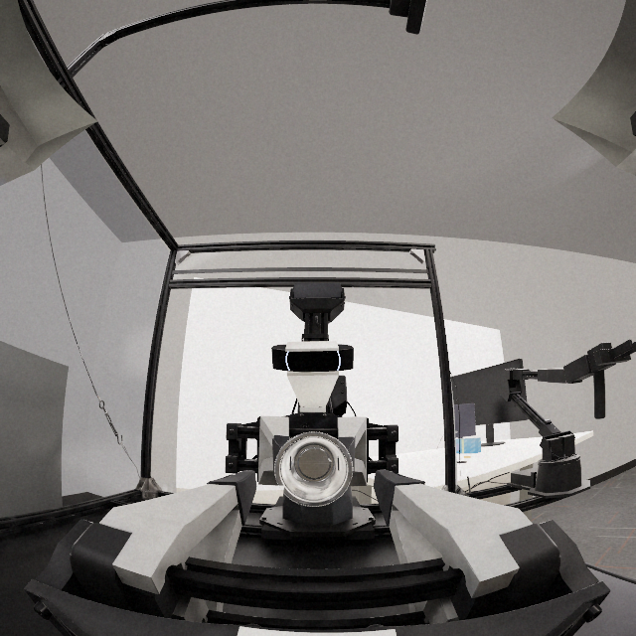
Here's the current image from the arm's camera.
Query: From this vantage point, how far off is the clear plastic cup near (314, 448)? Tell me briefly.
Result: It's 19.8 cm away.
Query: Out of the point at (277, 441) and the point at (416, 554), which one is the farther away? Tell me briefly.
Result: The point at (277, 441) is deeper.
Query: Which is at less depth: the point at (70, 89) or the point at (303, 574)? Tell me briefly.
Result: The point at (303, 574) is the nearer one.
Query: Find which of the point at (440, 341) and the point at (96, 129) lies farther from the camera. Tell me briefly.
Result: That would be the point at (440, 341).
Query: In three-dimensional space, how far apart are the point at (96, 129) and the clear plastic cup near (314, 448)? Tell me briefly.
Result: The distance is about 62.1 cm.
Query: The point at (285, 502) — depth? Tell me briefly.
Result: I'd estimate 49.1 cm.
